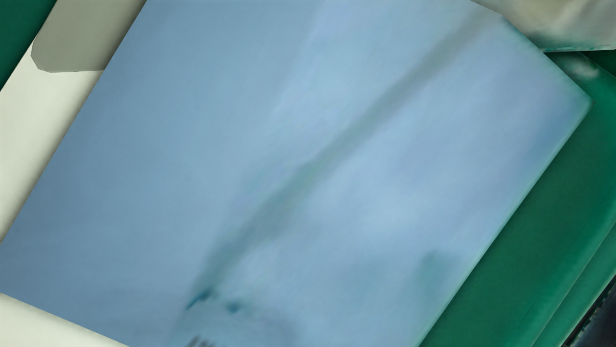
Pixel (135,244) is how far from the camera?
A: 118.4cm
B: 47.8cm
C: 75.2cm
B: 47.8cm
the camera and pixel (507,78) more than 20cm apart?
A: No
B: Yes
B: Yes
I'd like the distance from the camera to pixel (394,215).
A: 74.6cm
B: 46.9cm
B: 46.9cm
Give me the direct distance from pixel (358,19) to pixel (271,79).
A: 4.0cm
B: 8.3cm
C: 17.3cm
A: 4.0cm
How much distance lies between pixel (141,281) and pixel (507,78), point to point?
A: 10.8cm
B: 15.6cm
B: 15.6cm
